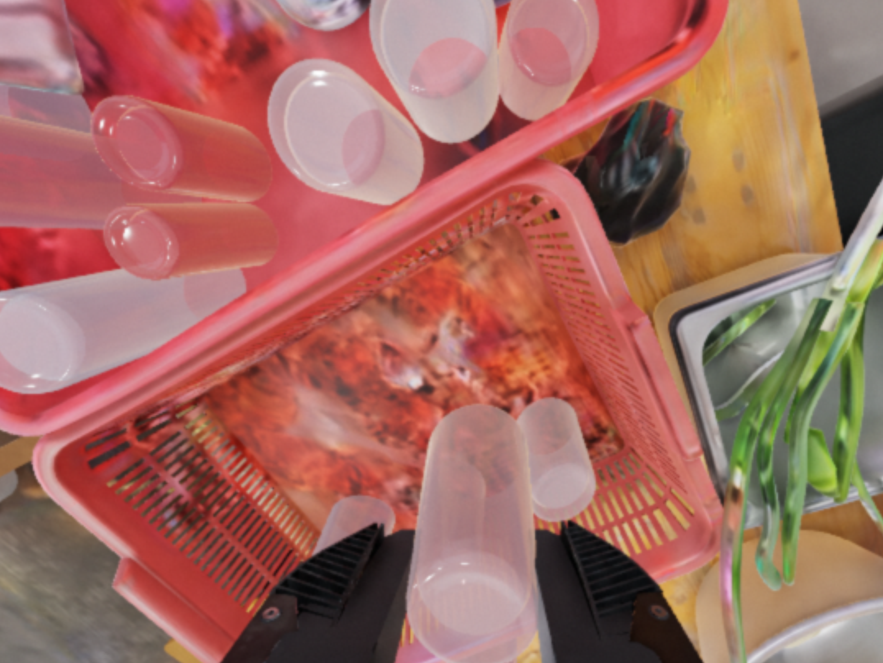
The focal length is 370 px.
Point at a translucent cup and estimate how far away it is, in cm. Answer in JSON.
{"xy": [471, 539], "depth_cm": 12.7}
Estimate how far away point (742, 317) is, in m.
0.314
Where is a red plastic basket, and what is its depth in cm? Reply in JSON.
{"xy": [373, 397], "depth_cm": 33.7}
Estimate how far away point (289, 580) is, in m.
0.121
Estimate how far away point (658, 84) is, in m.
0.165
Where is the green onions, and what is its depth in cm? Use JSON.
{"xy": [782, 388], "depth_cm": 23.5}
